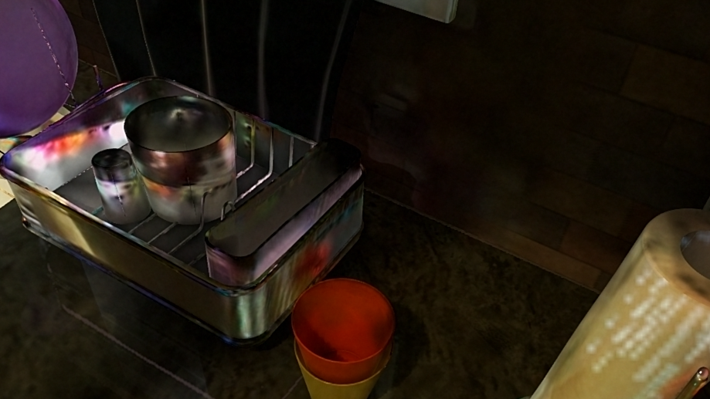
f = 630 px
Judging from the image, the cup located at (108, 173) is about 0.083 m long.
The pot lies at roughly 0.629 m from the camera.
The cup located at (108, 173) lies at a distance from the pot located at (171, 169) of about 0.068 m.
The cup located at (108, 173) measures 0.043 m across.
